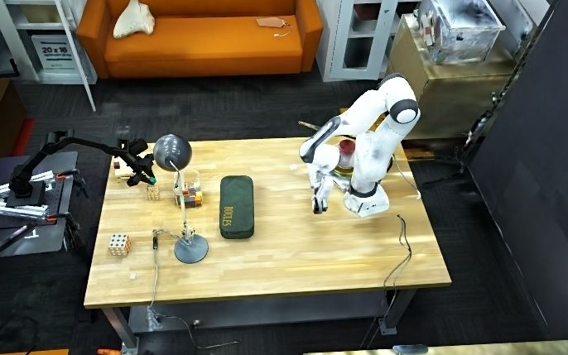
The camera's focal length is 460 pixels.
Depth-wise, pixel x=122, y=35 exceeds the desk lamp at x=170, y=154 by 1.9 m.
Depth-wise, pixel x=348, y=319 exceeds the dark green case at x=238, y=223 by 0.6 m.
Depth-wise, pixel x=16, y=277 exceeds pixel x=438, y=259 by 0.6 m.
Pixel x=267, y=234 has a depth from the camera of 2.1 m.
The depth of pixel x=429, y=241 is 2.1 m.
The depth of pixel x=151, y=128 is 3.5 m.
